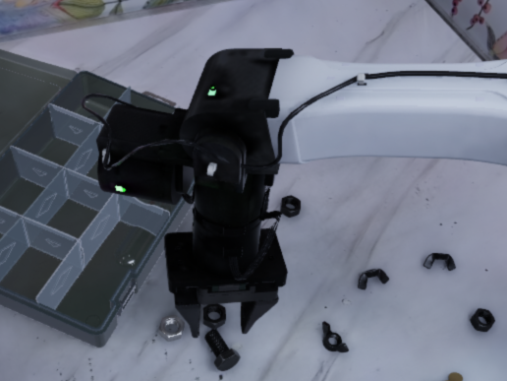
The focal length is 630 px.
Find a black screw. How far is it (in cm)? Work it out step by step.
Pixel: (218, 346)
Edges: (204, 336), (233, 367)
Size in the image = sqrt((233 - 204)^2 + (367 - 336)^2) = 42 px
Actual size: about 4.2 cm
Distance from the camera = focal length * actual size / size in the image = 630 * 4.2 / 42 = 63.0 cm
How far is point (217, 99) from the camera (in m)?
0.409
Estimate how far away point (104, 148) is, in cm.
47.1
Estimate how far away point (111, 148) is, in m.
0.469
